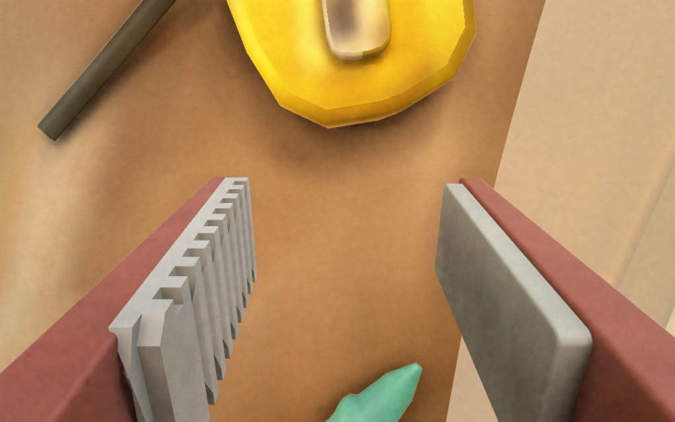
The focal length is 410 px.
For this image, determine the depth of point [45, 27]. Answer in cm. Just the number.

12.5

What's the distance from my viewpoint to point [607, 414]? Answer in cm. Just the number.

3.3

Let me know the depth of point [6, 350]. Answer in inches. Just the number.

5.7

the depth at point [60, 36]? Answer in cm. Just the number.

12.6

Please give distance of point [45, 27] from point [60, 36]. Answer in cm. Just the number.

0.5

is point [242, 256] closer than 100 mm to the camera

Yes

